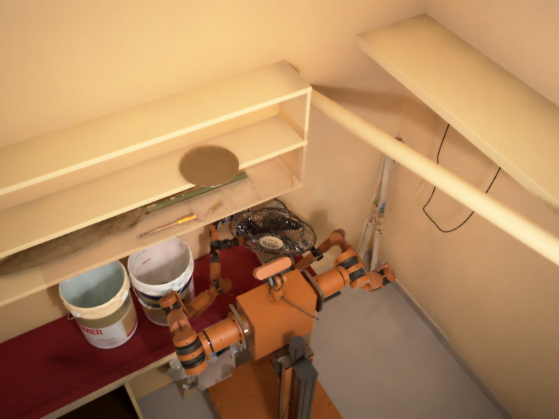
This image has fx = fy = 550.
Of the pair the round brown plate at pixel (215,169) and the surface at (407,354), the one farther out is the surface at (407,354).
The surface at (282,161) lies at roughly 2.84 m from the camera.
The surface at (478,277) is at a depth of 3.10 m.
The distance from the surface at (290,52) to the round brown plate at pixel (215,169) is 0.61 m.
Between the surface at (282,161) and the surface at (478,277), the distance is 1.31 m.
